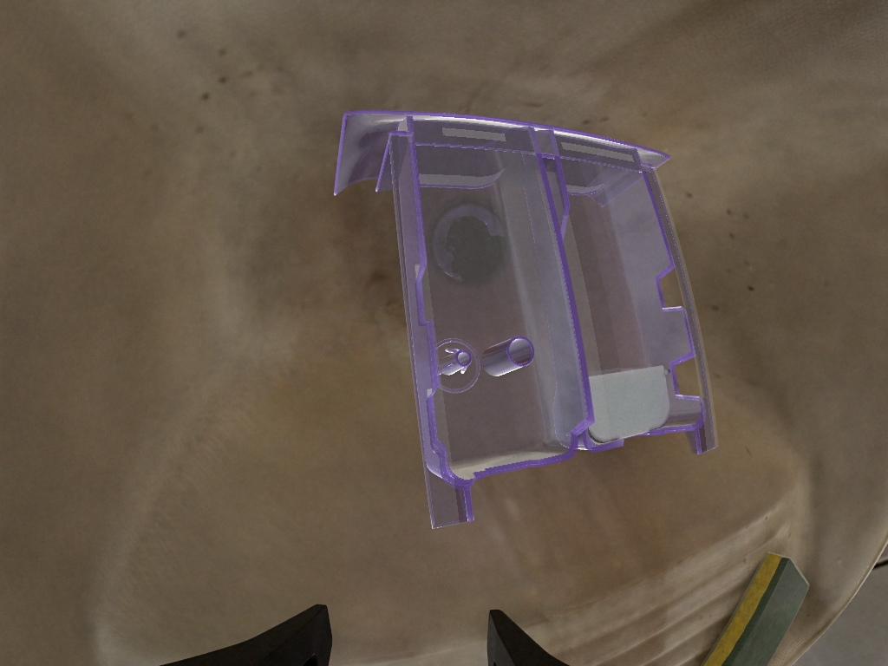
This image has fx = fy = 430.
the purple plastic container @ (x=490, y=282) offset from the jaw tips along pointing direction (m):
0.17
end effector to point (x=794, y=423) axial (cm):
17
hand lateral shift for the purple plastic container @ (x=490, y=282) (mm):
right: 37
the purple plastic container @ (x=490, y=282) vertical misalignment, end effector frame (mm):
up: 101
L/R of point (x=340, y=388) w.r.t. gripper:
left
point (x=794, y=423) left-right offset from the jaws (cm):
right: 30
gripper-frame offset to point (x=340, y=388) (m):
left: 0.06, then up: 0.03, then forward: 0.18
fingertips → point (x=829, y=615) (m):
0.41
